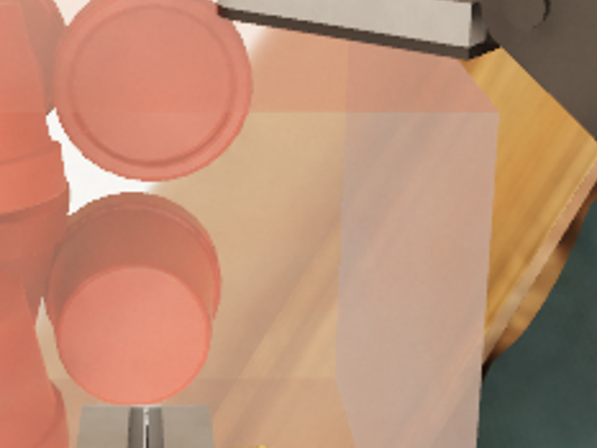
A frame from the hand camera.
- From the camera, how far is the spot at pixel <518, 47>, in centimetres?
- That's 19.2 centimetres.
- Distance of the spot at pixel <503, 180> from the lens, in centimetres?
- I'd estimate 36.1 centimetres.
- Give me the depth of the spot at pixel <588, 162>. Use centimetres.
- About 32.8 centimetres.
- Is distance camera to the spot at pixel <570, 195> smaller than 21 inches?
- yes
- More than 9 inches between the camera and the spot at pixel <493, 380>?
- yes
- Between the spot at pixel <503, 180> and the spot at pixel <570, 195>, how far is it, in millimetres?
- roughly 34 millimetres
